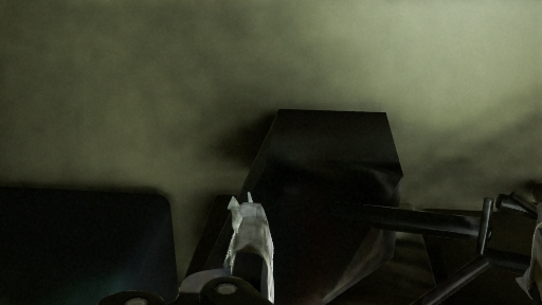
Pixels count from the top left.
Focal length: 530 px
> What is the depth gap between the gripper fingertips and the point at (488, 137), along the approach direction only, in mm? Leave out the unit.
131
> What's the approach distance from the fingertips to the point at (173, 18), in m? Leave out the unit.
0.130
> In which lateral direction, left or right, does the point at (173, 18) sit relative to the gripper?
left
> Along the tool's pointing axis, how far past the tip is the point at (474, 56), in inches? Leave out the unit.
4.9
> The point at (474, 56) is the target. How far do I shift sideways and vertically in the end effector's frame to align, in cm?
right 6.4 and up 4.3
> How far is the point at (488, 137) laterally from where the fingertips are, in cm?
right 7.9
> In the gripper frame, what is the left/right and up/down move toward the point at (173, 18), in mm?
left 98 and up 62
